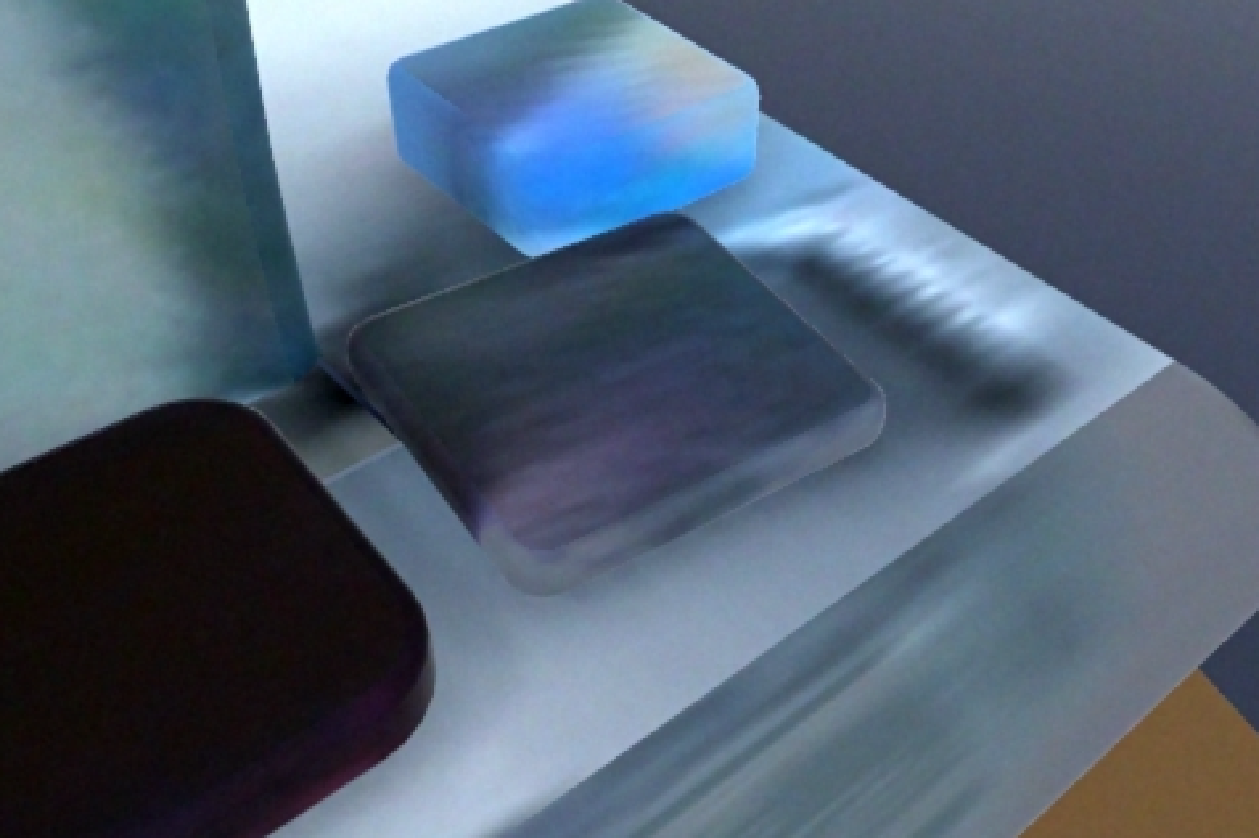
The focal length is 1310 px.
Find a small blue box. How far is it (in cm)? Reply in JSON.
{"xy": [596, 85], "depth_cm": 29.9}
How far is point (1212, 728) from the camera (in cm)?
71.8
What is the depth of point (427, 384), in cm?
24.5
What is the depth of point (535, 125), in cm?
28.5
